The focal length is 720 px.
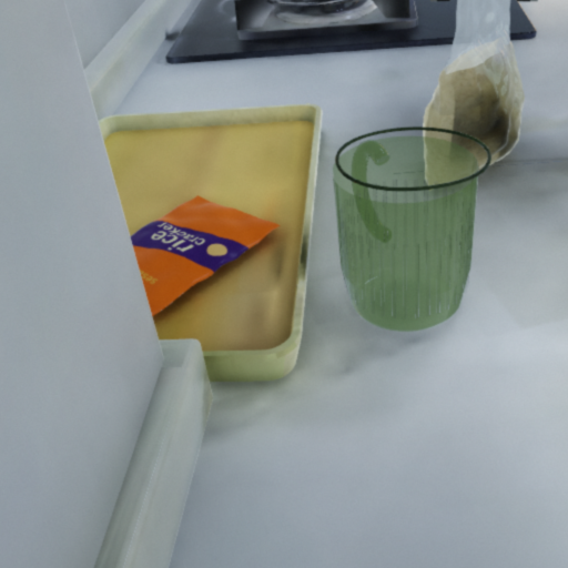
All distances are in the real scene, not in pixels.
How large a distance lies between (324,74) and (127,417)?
0.57 metres

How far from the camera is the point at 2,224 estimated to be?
21.3 centimetres

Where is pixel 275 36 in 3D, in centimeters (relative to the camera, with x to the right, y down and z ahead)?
(-1.0, -30.2, 88.4)

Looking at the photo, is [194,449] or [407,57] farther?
[407,57]

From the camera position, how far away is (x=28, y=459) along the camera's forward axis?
223 mm

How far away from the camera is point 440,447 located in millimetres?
353

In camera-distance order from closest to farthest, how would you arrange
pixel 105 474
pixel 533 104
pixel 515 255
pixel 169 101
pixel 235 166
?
pixel 105 474, pixel 515 255, pixel 235 166, pixel 533 104, pixel 169 101

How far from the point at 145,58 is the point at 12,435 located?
0.73 metres

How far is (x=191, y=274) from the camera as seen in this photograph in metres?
0.46

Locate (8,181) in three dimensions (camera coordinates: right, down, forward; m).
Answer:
(-0.082, -0.030, 0.218)

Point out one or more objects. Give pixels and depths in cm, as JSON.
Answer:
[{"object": "green clear cup", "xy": [424, 275], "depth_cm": 39.3}, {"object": "orange snack packet", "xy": [178, 247], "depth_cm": 48.3}]

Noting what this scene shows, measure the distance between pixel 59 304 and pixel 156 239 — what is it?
0.25 metres

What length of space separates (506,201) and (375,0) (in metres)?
0.46

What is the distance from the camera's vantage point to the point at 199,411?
366 mm

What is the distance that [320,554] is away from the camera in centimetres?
31.3

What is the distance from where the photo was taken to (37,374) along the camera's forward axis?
0.757ft

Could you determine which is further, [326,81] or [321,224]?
[326,81]

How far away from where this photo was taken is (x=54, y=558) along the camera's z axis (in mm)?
238
